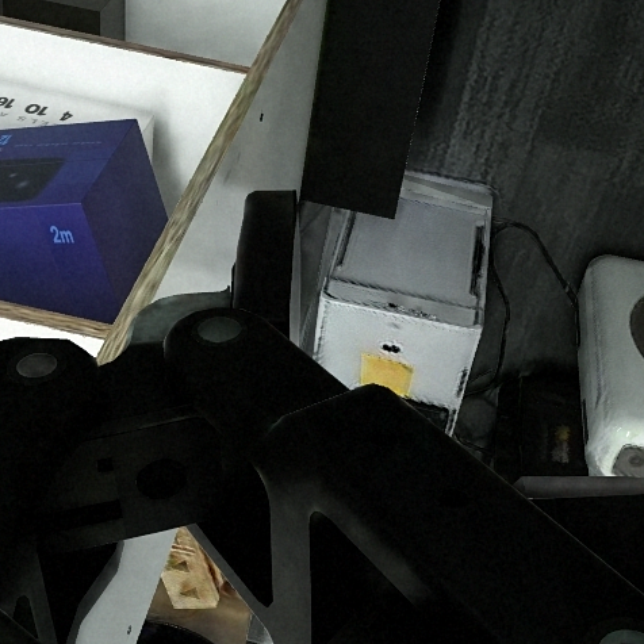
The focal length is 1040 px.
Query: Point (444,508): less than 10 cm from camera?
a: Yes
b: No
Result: a
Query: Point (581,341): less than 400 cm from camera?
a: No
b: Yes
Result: b
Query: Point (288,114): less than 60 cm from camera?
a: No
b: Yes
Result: a
